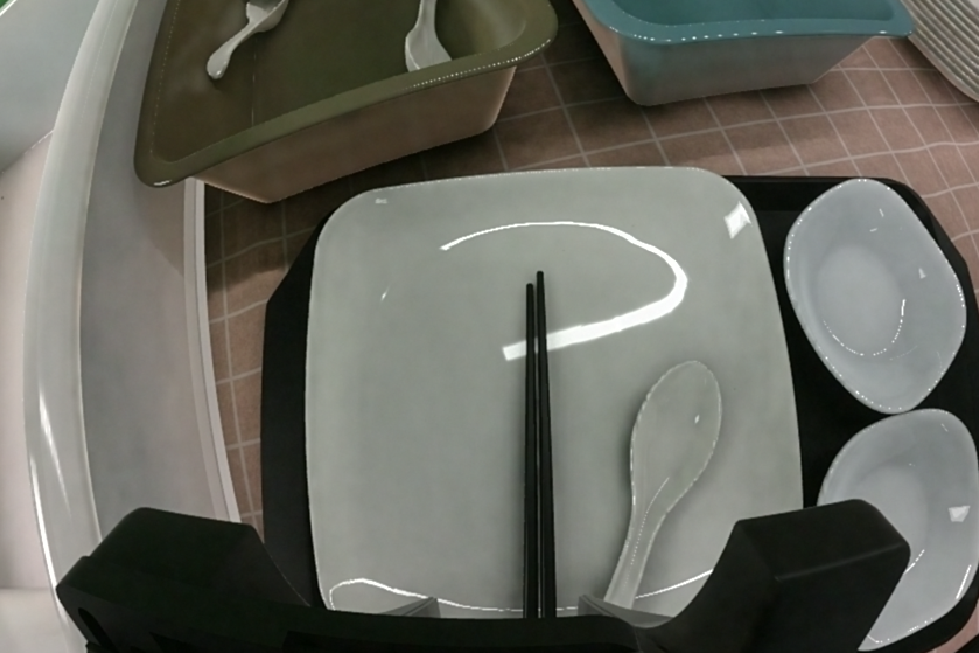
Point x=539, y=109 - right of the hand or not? yes
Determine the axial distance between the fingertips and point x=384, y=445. 9.9 centimetres
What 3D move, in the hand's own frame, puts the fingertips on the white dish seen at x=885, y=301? 22.9 centimetres to the right, 6.9 centimetres up, 12.6 centimetres forward
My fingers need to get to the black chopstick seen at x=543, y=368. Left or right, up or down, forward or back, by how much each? 1.7 centimetres to the right, 3.9 centimetres up, 10.7 centimetres forward
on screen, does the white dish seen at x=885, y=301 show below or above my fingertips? above
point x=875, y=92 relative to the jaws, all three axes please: 29.5 centimetres to the right, 21.8 centimetres up, 22.6 centimetres forward
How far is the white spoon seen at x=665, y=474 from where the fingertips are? 11.1 centimetres
